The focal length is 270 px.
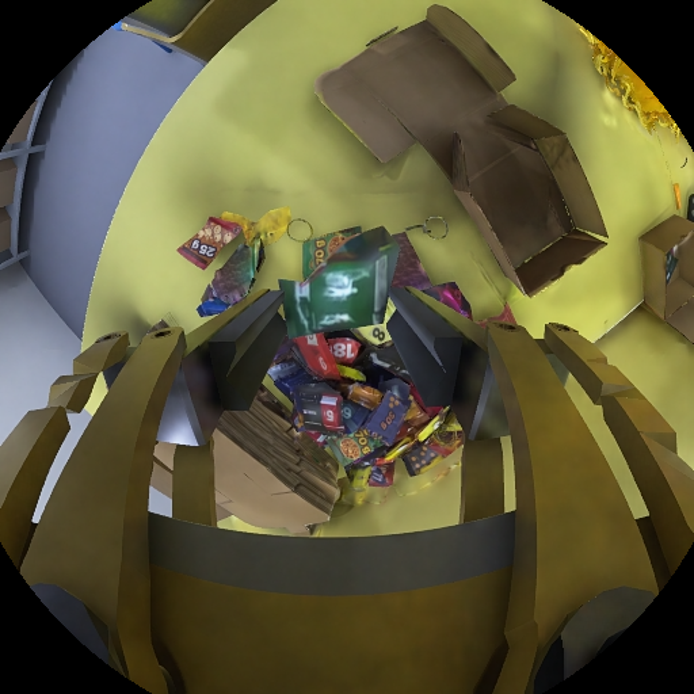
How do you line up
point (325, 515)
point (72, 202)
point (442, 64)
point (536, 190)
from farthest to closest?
1. point (72, 202)
2. point (325, 515)
3. point (536, 190)
4. point (442, 64)

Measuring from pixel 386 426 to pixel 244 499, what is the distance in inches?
11.79

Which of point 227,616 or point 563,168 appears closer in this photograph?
point 227,616

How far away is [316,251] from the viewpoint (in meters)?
0.25

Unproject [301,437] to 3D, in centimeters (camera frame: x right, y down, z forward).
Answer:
(-6.8, 13.5, 39.1)

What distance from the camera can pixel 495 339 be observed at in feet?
0.15

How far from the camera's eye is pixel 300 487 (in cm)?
34.9

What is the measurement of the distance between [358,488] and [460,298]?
0.29 m

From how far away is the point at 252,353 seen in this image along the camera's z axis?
8.5cm

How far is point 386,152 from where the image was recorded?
0.19 metres

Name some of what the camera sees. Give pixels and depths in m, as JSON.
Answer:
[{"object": "open brown cardboard box", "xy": [515, 193], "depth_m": 0.203}, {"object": "green packet", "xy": [362, 286], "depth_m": 0.120}, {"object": "cardboard sheet", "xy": [258, 494], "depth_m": 0.361}]

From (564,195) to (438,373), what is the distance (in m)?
0.28

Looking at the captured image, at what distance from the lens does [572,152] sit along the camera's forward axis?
0.427 ft

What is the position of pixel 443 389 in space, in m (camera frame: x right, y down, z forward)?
(0.025, 0.011, 0.068)

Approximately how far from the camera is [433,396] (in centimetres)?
6.9

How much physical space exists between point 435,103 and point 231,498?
596mm

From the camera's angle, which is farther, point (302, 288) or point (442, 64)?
point (442, 64)

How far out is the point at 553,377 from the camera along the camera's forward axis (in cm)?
3.1
